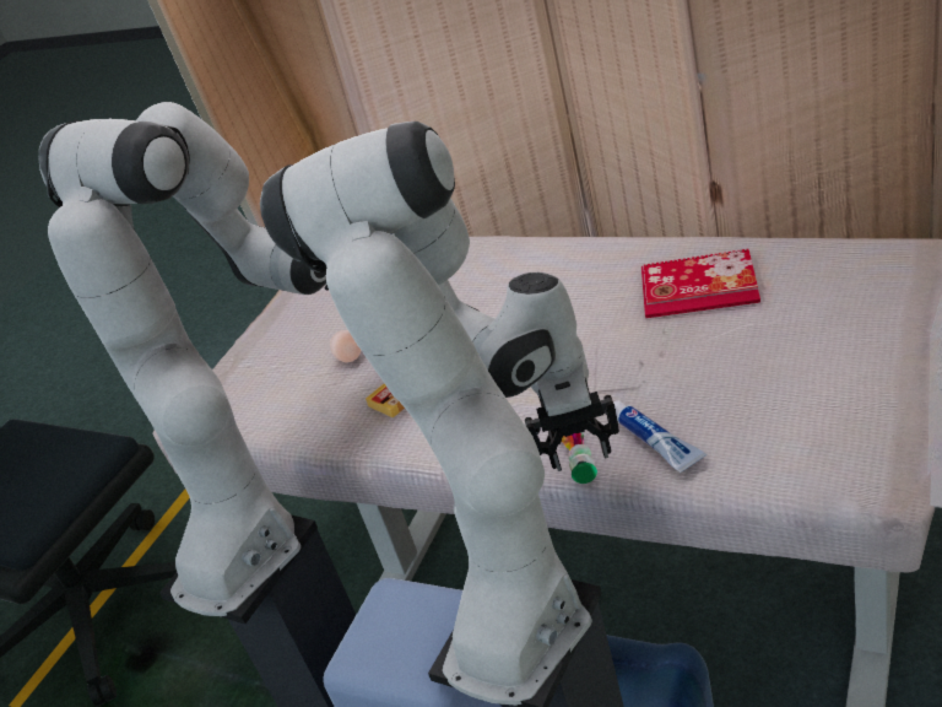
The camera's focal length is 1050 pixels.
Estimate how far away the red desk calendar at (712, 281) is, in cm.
193.4
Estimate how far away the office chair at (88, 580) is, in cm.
252.4
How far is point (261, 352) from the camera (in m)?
2.167
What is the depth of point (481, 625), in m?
1.353
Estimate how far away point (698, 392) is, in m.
1.754
